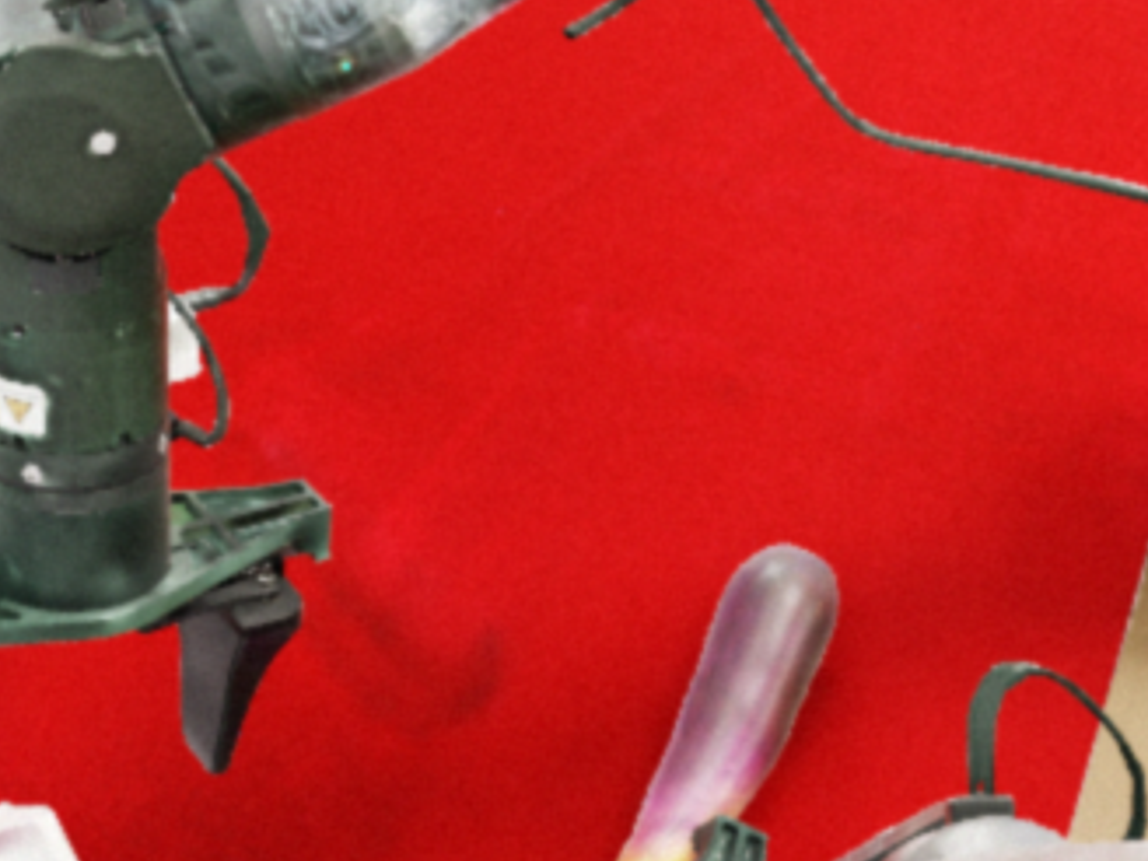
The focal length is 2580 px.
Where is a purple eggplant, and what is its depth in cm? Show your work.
Pixel: (736, 694)
Edges: (679, 711), (780, 751)
Span in pixels = sqrt((780 - 679)**2 + (751 - 711)**2) = 109 px
Physical span ~ 4.0 cm
Distance from the camera = focal length * physical span / span in pixels = 2580 * 4.0 / 109 = 94.7 cm
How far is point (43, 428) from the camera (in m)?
0.713
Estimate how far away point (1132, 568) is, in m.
1.021
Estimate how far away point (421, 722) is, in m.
0.974
